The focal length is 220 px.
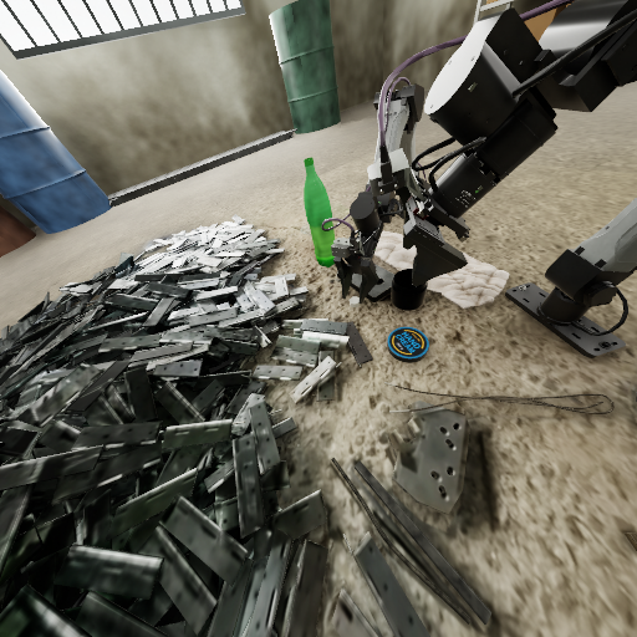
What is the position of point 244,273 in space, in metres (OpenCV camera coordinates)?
(-0.267, -0.164, 0.804)

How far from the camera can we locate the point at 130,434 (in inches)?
15.61

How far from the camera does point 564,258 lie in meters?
0.40

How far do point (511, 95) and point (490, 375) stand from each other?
0.42 m

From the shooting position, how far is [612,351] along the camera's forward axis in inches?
16.09

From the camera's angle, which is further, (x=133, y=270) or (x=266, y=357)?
(x=133, y=270)

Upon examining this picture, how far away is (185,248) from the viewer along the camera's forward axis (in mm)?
1095

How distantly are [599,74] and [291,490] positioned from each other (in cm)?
59.2

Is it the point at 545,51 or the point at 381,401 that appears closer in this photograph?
the point at 545,51

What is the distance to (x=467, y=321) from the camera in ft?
1.71

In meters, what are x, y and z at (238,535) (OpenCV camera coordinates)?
(-0.122, 0.330, 0.339)

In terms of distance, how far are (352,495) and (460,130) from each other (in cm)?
49.5

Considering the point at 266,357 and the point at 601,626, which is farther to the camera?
the point at 266,357

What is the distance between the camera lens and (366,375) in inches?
19.06

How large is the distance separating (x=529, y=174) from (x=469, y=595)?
132.0cm

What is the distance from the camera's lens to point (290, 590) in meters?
0.30

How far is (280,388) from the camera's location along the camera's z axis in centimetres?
50.4
